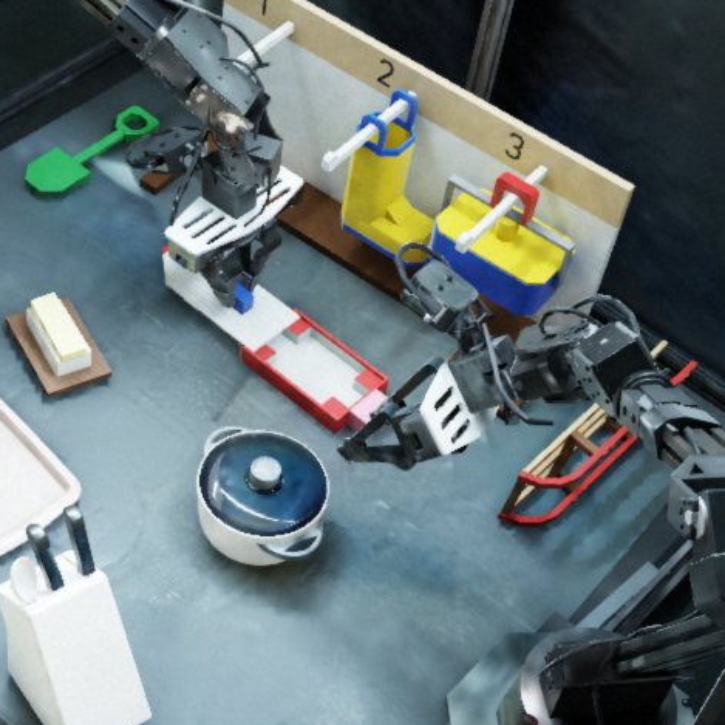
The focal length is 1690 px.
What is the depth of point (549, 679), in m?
1.27
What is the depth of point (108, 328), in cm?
166.0
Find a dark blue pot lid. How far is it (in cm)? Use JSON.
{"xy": [279, 500], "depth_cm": 145.9}
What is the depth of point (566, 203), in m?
1.58
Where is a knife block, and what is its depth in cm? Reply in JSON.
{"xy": [93, 673], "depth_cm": 132.1}
